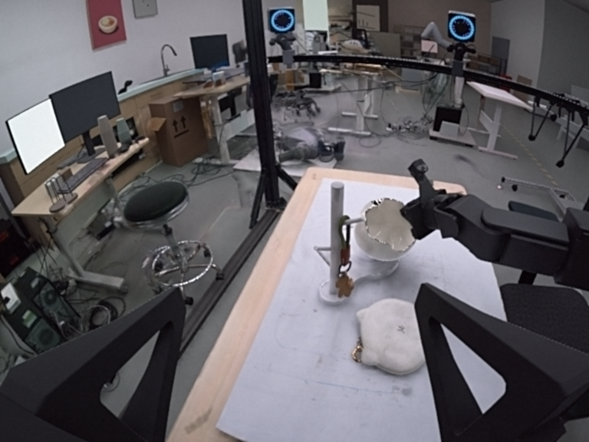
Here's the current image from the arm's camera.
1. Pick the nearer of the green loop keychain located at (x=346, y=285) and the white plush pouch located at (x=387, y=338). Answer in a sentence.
Checking the green loop keychain located at (x=346, y=285) against the white plush pouch located at (x=387, y=338), the one with less depth is the white plush pouch.
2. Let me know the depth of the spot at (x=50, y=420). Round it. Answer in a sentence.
From the look of it, the spot at (x=50, y=420) is 3 cm from the camera.
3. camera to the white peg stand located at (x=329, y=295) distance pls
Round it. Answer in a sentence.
From the look of it, the white peg stand located at (x=329, y=295) is 54 cm from the camera.
